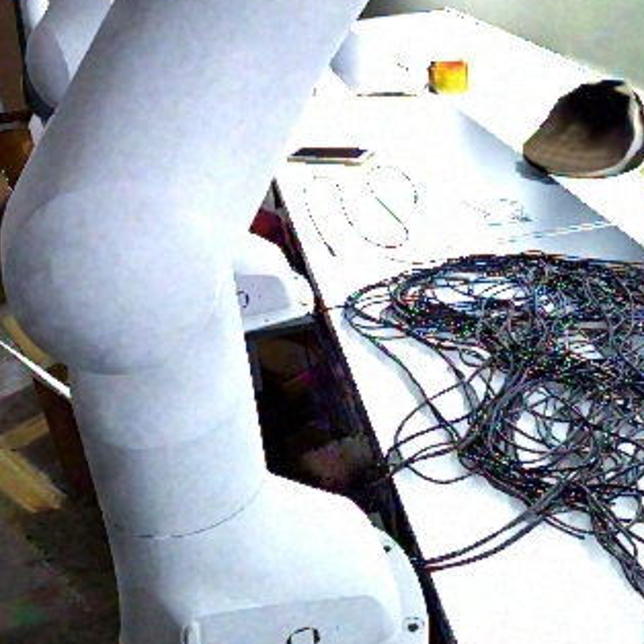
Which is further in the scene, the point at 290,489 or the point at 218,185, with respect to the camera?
the point at 290,489

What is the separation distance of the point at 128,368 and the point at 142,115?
0.114 m

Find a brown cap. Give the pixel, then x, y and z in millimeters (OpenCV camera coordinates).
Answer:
[587, 144], at (431, -288, 1378)

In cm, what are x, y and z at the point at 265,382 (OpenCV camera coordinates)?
(-10.4, 11.1, 156.0)

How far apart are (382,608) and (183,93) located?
37.1 centimetres

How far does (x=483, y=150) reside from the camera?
5.086 feet

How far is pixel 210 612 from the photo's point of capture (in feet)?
1.743

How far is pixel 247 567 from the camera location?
1.767 feet

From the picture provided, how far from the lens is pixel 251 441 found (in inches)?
20.79

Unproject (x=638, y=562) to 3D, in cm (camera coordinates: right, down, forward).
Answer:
(23.6, 17.9, 64.1)

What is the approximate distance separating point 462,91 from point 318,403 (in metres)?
0.834

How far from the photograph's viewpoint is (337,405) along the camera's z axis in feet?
6.498

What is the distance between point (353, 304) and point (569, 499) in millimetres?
414

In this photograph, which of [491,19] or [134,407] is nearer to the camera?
[134,407]

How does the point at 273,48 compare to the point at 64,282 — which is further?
the point at 273,48

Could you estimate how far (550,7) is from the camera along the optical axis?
2168 mm

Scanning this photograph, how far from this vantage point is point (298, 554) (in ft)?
1.827

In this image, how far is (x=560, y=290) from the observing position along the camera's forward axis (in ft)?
3.368
